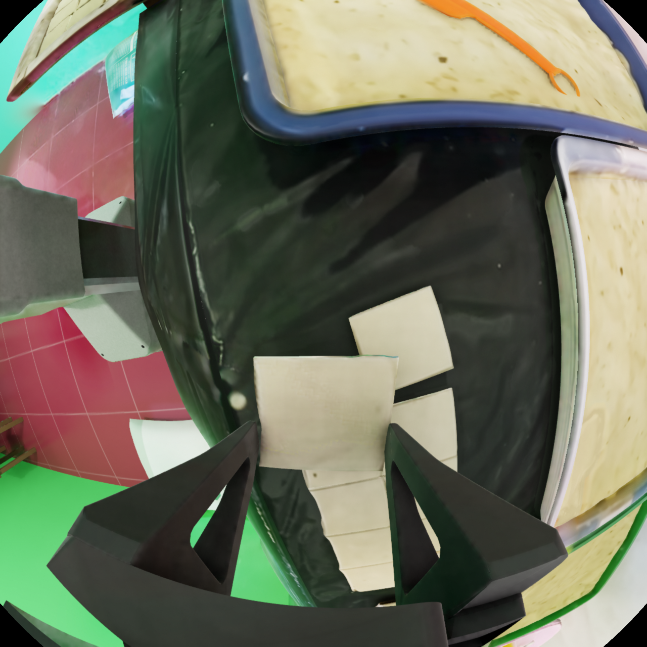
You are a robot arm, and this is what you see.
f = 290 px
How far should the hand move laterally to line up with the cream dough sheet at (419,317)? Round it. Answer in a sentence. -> Laterally, the cream dough sheet at (419,317) lies away from the gripper tips by 5cm right.
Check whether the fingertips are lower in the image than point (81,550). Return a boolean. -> False.
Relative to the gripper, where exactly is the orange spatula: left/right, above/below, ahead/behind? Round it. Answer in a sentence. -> The move that takes the tool tip to the orange spatula, in its own frame, is 8cm right, 25cm up and 11cm forward.
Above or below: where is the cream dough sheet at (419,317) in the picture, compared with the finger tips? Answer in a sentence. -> The cream dough sheet at (419,317) appears above the finger tips in the picture.
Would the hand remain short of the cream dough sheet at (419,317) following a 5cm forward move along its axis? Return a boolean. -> true
